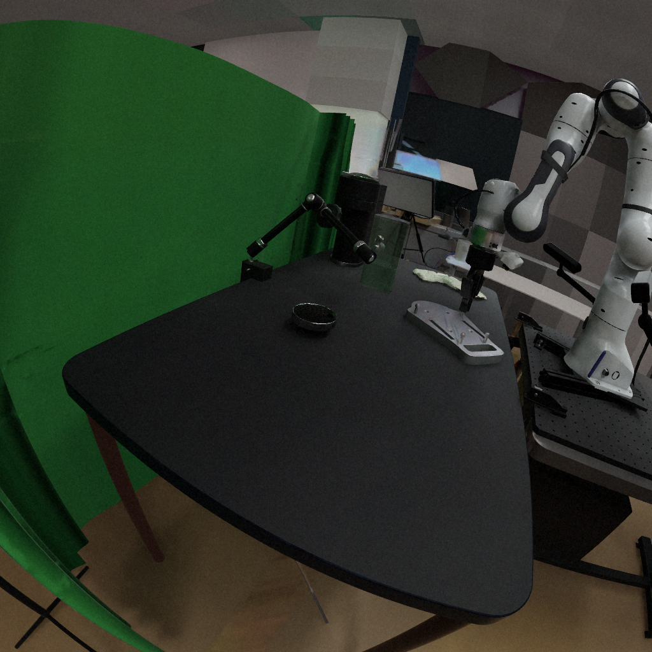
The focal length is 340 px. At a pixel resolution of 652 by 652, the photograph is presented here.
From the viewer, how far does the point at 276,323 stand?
66.5cm

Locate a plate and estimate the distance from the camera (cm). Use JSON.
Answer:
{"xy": [466, 345], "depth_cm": 69.4}

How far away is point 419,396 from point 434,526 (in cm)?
24.7

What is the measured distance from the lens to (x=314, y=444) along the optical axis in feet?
1.311

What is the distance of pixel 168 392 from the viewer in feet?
1.388

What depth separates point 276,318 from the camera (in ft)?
2.247

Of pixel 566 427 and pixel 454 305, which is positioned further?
pixel 454 305

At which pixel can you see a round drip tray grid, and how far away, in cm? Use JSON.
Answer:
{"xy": [308, 310], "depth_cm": 66.8}

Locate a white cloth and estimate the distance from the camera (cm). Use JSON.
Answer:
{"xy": [451, 283], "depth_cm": 115.8}

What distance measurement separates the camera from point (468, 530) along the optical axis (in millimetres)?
307

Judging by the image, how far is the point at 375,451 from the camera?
0.405 meters

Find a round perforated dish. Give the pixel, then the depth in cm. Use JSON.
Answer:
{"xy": [320, 328], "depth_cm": 62.3}

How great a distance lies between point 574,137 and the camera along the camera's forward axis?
1.706ft

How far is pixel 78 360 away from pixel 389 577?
1.677 feet

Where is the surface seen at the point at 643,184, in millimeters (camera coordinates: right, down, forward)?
(680, -303, 448)

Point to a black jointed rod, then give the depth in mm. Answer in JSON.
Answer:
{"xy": [329, 216], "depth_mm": 795}

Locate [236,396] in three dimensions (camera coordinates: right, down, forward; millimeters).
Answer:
(-124, 97, 450)

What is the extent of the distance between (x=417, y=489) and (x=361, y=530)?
94 millimetres

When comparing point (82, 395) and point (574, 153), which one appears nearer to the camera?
point (82, 395)

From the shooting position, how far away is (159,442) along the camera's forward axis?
0.344 m

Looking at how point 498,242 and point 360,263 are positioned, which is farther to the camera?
point 360,263

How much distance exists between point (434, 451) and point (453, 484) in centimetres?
5.9
